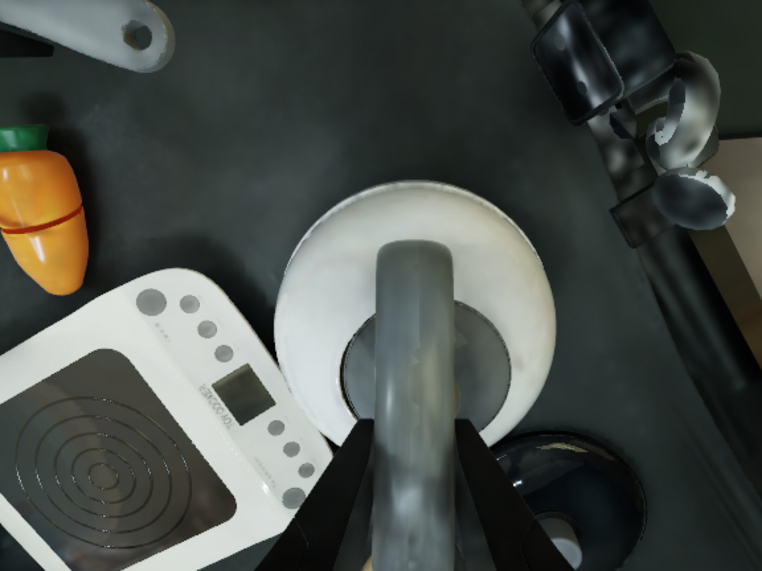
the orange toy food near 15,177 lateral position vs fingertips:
6.9 inches left
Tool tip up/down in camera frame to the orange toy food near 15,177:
up
